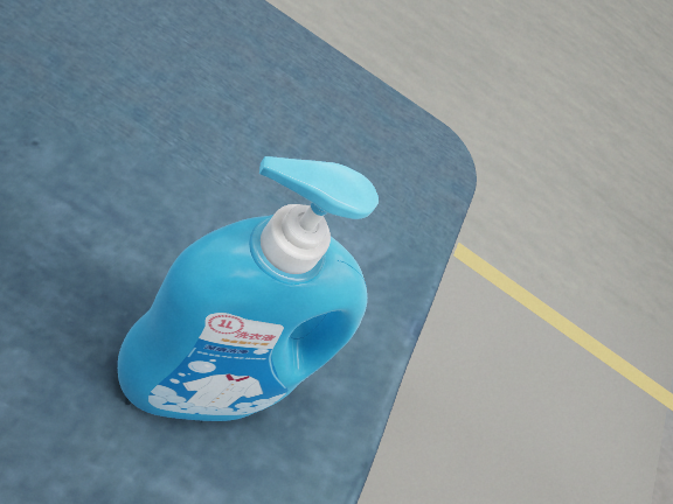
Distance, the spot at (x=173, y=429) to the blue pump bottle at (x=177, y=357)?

11.1 centimeters

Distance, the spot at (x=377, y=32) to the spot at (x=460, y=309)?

74.6 centimeters

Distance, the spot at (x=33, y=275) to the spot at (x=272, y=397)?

20.5 centimeters

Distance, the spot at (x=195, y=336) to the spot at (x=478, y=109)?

171.8 centimeters

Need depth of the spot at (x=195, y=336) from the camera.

51.1 centimeters

